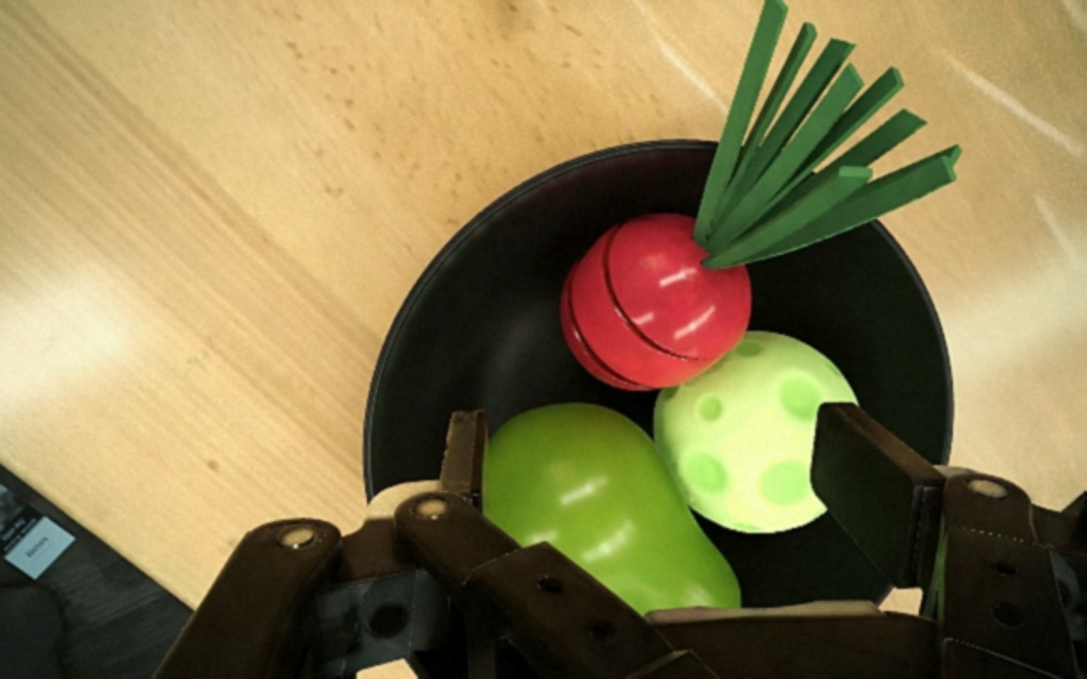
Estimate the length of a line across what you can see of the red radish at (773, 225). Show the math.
Physical size ≈ 8.0 cm
Edges: (689, 357), (864, 83)
Apparent size = √((864 − 689)² + (357 − 83)²) = 325 px
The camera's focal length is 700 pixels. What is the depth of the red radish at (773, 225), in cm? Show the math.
Distance = focal length × physical size / apparent size = 700 × 8.0 / 325 = 17.2 cm
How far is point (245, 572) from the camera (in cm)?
8.9
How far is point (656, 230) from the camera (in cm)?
19.7
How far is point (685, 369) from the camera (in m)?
0.202
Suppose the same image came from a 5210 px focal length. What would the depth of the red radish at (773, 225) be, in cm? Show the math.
Distance = focal length × physical size / apparent size = 5210 × 8.0 / 325 = 128.2 cm
